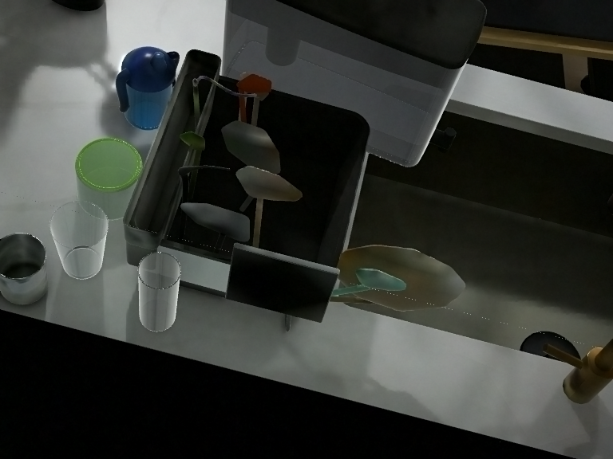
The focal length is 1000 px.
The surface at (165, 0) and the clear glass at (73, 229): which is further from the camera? surface at (165, 0)
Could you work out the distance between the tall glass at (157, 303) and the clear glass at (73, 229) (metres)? 0.18
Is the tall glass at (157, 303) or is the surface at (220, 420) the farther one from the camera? surface at (220, 420)
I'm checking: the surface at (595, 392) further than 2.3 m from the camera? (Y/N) N
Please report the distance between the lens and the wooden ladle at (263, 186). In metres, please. 1.20
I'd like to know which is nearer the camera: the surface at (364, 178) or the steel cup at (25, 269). steel cup at (25, 269)
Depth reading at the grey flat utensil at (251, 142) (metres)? 1.27
